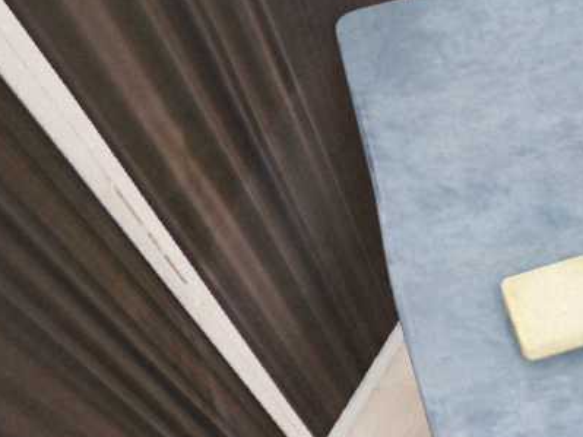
Measure the straight-line distance from the spot at pixel 411,209 to the spot at pixel 240,18.
(A) 27.1 centimetres
(B) 46.5 centimetres
A
What's the z-distance of the spot at pixel 513,417 from the camera?
(A) 187.0 centimetres
(B) 74.0 centimetres
(C) 117.7 centimetres
B
Depth-wise, the yellow sponge at pixel 570,287 or the spot at pixel 439,62: which comes first?
(A) the spot at pixel 439,62
(B) the yellow sponge at pixel 570,287
B
More than 220 centimetres between the camera and the spot at pixel 240,18?
(A) Yes
(B) No
B
How far does the camera sit from the spot at pixel 387,108?
(A) 61.0 centimetres
(B) 97.1 centimetres
B
Range to the spot at pixel 411,209?
(A) 88.8 centimetres
(B) 216.6 centimetres
(C) 56.9 centimetres
(D) 138.7 centimetres
A
